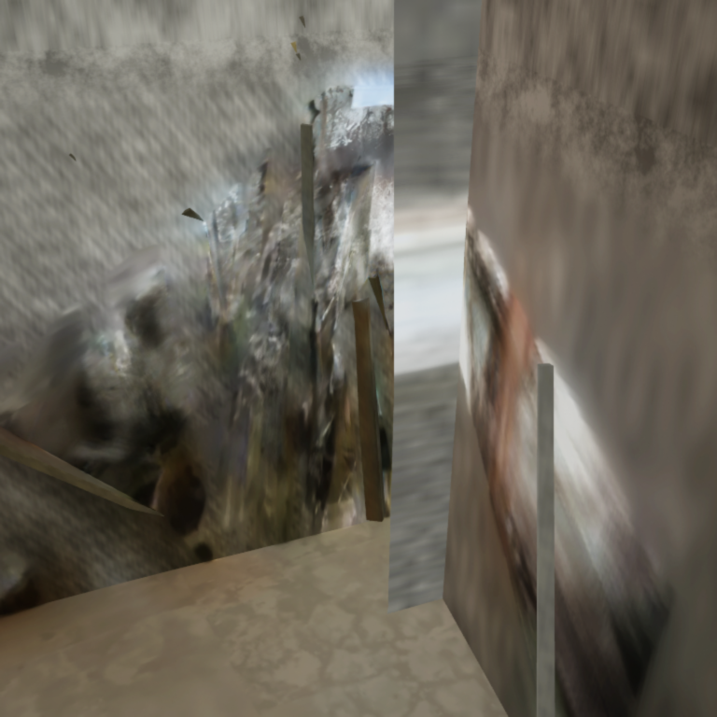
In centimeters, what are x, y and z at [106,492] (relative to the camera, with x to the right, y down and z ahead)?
(-64.1, 34.1, 219.7)

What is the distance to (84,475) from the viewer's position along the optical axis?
2157 mm

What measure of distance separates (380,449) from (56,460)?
2.960 feet

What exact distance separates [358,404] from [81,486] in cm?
76.4

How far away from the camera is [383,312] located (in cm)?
229.7

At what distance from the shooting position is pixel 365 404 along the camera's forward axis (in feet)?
7.902

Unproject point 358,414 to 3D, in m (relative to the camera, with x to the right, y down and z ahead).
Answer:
(0.001, 0.159, 2.432)

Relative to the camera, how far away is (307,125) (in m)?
1.969

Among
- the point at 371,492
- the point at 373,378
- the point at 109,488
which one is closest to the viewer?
the point at 109,488

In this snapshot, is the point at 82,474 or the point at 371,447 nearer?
the point at 82,474

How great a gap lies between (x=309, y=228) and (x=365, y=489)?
858 mm

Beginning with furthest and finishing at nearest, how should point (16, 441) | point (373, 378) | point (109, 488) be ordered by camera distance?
point (373, 378), point (109, 488), point (16, 441)

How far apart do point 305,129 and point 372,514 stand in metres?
1.196

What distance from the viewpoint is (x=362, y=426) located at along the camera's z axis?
2.449m

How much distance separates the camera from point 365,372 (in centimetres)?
235.3

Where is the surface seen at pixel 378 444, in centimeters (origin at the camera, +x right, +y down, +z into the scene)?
(5.8, 24.9, 249.1)

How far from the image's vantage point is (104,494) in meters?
2.201

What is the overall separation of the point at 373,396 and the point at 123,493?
0.714 metres

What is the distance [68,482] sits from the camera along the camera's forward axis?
2.136 meters

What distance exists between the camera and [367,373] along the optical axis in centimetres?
235.4

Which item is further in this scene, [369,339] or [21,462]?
[369,339]

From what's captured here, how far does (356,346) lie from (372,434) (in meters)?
0.287
